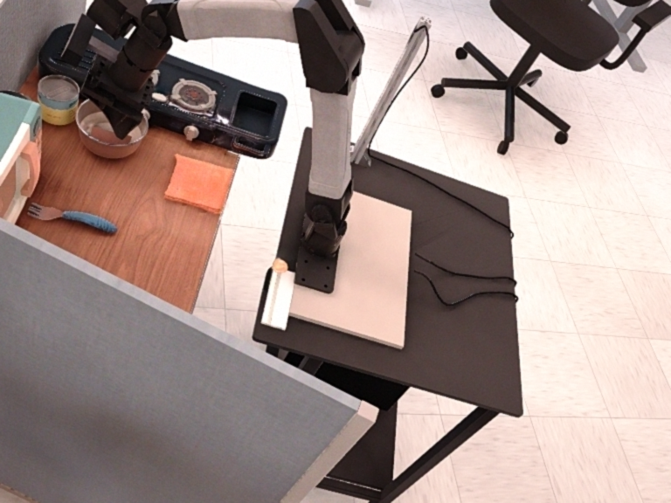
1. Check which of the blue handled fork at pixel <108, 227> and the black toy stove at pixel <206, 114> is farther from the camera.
The black toy stove.
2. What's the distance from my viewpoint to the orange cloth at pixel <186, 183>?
122.1 cm.
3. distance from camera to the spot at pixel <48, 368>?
104.1 cm.
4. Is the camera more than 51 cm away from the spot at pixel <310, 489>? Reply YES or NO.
YES.
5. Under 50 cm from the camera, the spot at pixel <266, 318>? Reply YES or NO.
NO.
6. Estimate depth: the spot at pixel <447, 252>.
136.5 cm.
